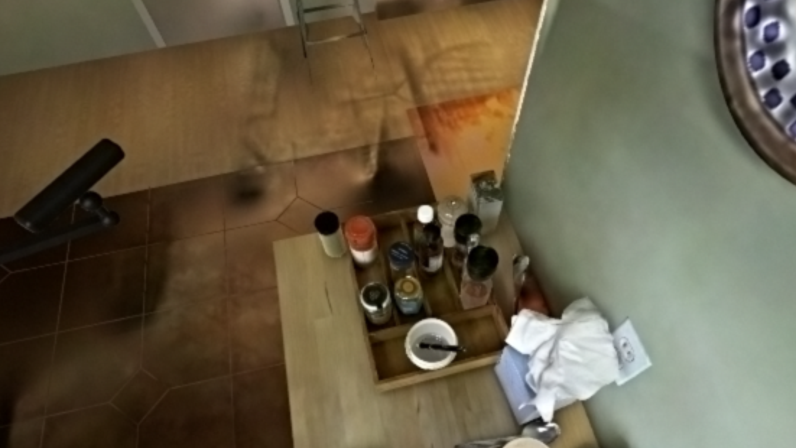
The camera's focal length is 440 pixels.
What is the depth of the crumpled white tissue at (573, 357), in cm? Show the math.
Physical span ≈ 12.9 cm
Opposite edges: (529, 367), (615, 348)
Span in the image = √((615 - 529)² + (367 - 348)²) = 88 px
Distance = focal length × physical span / span in the image = 440 × 12.9 / 88 = 64.5 cm
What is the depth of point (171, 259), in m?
2.018
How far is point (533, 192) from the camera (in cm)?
83.0
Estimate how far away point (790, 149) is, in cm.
31.4
